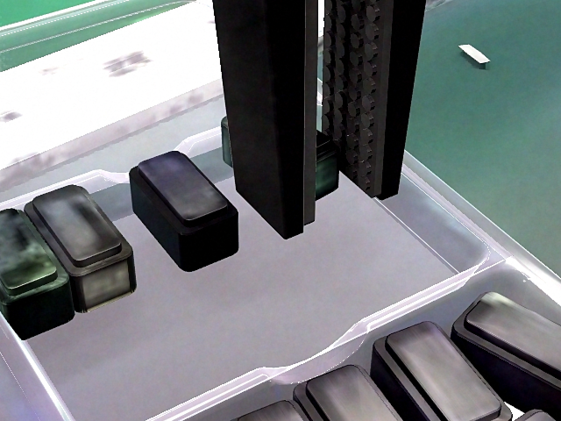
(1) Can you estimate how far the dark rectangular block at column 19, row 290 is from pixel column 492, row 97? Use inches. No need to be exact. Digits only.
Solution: 6
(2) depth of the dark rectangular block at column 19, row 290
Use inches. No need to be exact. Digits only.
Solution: 8
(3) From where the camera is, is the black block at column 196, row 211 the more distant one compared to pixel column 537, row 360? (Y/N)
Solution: Y
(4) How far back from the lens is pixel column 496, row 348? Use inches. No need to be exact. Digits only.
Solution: 8
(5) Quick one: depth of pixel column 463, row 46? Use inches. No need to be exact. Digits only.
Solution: 12
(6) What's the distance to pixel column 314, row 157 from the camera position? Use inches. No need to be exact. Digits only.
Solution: 8
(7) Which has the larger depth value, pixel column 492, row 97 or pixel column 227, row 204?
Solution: pixel column 492, row 97
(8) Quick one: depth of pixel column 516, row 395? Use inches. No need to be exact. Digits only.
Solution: 8
